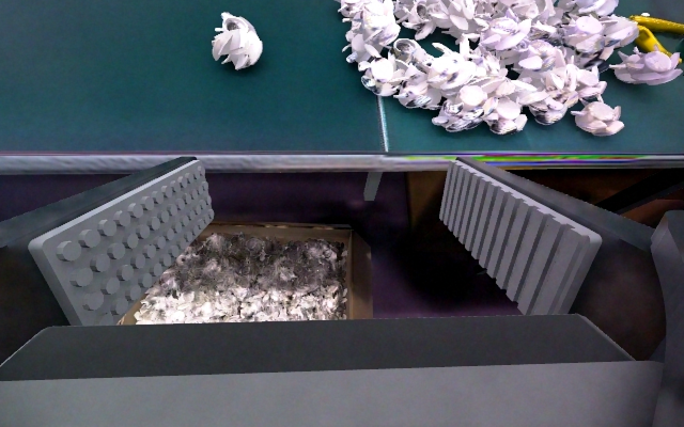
1. Depth reading at the white fan at (448, 76) (cm)? Reply in plain English.
The white fan at (448, 76) appears at a camera distance of 25.5 centimeters.
2. Depth reading at the surface at (298, 73) (cm)? Reply in plain English.
The surface at (298, 73) appears at a camera distance of 30.9 centimeters.
3. Depth reading at the surface at (53, 4) (cm)? Reply in plain English.
The surface at (53, 4) appears at a camera distance of 34.7 centimeters.
4. Depth reading at the surface at (73, 167) (cm)? Reply in plain English.
The surface at (73, 167) appears at a camera distance of 26.7 centimeters.
5. Depth reading at the surface at (71, 159) (cm)? Reply in plain English.
The surface at (71, 159) appears at a camera distance of 25.7 centimeters.
6. Depth reading at the surface at (289, 179) (cm)? Reply in plain English.
The surface at (289, 179) appears at a camera distance of 111.2 centimeters.
